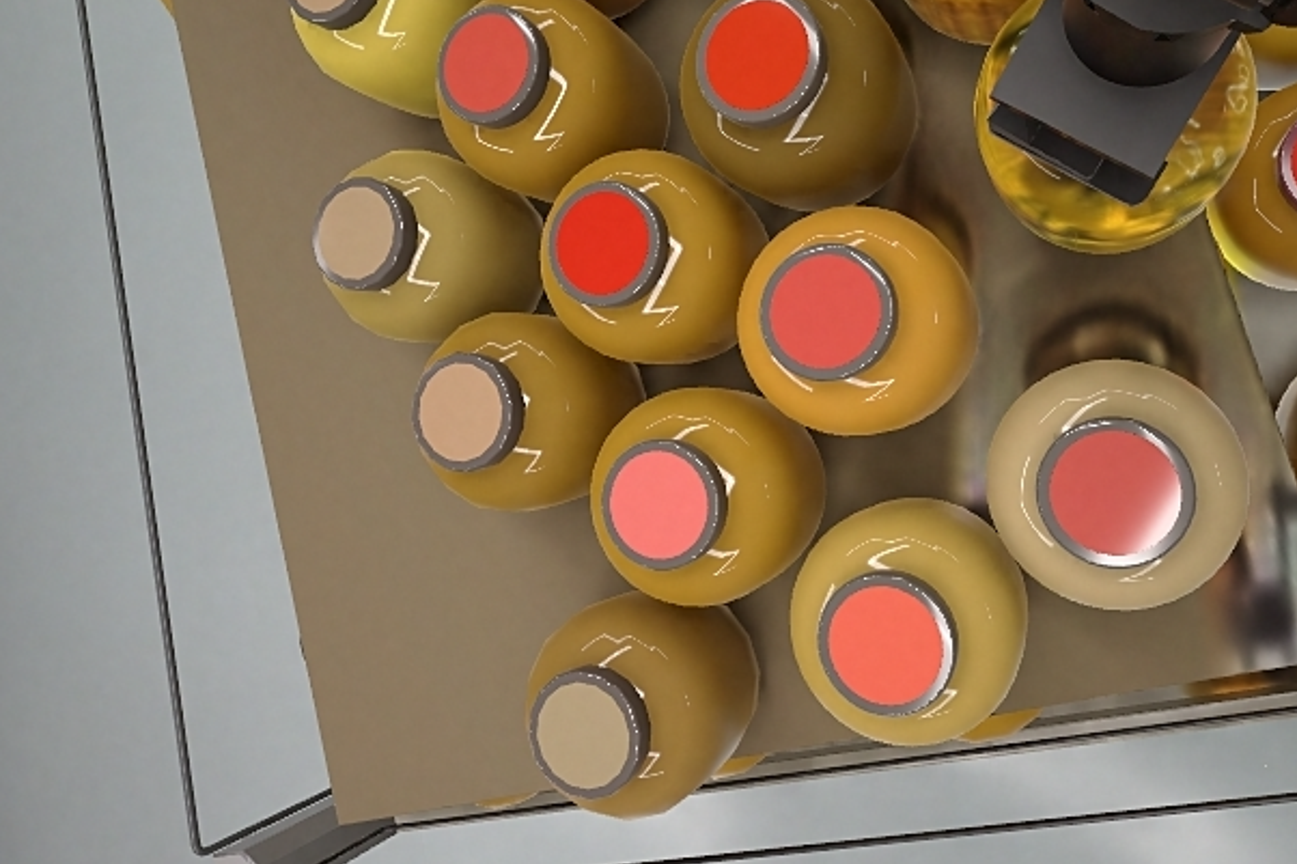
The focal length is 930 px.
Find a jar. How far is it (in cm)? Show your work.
Position in the image: (735, 462)
Opposite edges: (590, 496), (825, 496)
Span in the image = 825 - 590 = 235 px
Real span ≈ 13.6 cm
Depth = focal length × real span / span in the image = 930 × 13.6 / 235 = 53.8 cm
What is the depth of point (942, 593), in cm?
45.5
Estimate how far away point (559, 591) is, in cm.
65.4
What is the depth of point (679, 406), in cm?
51.2
